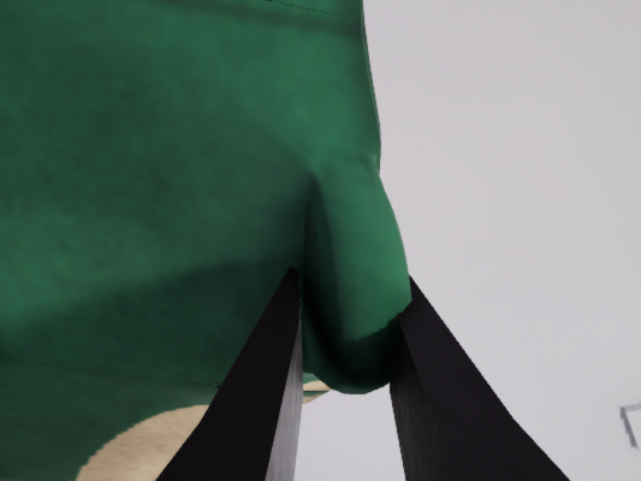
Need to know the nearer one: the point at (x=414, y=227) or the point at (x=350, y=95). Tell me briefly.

The point at (x=350, y=95) is closest.

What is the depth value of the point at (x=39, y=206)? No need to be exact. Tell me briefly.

Around 14 cm.

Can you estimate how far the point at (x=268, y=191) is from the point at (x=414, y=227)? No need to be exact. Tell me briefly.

My estimate is 62 cm.

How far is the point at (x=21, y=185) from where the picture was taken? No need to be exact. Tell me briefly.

13 cm, roughly.

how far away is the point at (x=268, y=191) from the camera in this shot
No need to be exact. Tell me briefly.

Approximately 13 cm.

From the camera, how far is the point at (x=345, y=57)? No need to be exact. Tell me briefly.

12 cm.

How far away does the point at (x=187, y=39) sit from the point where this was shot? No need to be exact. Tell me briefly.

Maybe 12 cm.

